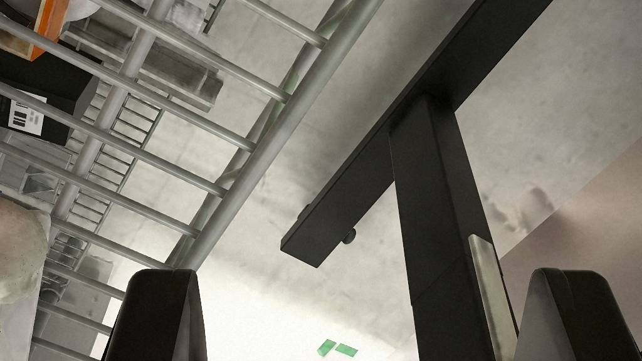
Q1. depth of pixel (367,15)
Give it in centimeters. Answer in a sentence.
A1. The photo places pixel (367,15) at a depth of 17.5 cm.

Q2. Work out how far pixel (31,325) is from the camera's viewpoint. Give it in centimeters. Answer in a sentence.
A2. The photo places pixel (31,325) at a depth of 24.3 cm.

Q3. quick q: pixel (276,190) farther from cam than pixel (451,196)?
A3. yes

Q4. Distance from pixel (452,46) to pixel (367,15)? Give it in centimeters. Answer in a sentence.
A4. The estimated distance from pixel (452,46) to pixel (367,15) is 72.2 cm.

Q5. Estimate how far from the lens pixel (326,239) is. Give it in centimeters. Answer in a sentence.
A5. Pixel (326,239) has a depth from the camera of 105.2 cm.

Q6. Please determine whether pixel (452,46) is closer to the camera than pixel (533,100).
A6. yes

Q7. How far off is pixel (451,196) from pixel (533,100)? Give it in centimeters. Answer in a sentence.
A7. Going straight from pixel (533,100) to pixel (451,196) covers 38.6 cm.

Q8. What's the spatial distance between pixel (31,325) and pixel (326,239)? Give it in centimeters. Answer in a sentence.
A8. Going straight from pixel (31,325) to pixel (326,239) covers 81.8 cm.

